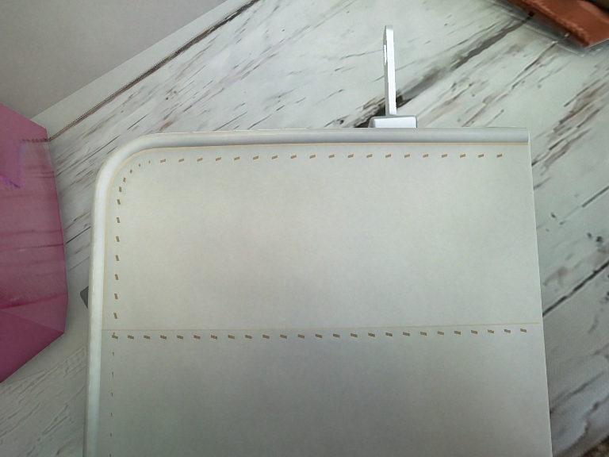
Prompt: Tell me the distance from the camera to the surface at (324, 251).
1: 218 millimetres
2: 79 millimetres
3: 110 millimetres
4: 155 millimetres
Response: 2

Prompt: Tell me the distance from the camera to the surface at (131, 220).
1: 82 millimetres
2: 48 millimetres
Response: 1

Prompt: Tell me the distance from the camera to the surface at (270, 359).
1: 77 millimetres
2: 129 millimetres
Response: 1

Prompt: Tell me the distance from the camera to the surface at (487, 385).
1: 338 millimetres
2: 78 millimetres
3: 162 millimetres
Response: 2

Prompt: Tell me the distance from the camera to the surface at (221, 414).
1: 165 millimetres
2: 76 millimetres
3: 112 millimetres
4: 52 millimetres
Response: 2

